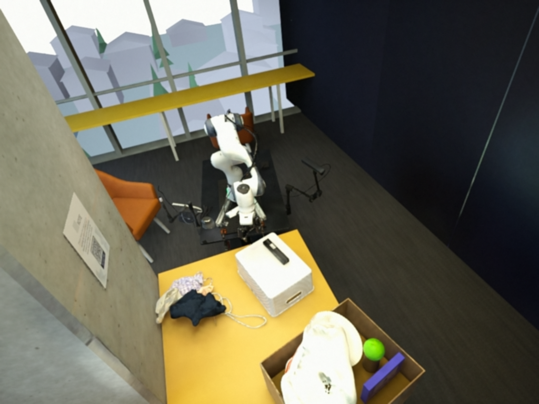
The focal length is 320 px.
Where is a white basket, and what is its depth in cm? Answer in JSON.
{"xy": [271, 287], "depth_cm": 159.9}
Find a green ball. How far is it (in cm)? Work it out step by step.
Pixel: (374, 347)
Edges: (366, 356), (381, 342)
Span in the image = sqrt((381 - 366)^2 + (356 - 342)^2) = 21 px
Real span ≈ 7.7 cm
Depth = focal length * real span / span in the image = 320 * 7.7 / 21 = 117.3 cm
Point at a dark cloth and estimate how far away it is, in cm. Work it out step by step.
Pixel: (203, 309)
Edges: (171, 318), (214, 297)
Span in the image = sqrt((214 - 171)^2 + (318 - 297)^2) = 48 px
Real span ≈ 23.3 cm
Depth = focal length * real span / span in the image = 320 * 23.3 / 48 = 155.3 cm
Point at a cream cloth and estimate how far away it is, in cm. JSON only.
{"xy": [171, 294], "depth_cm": 166.5}
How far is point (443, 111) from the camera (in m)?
2.326
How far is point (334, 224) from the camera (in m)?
3.081
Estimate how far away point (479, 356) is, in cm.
207.4
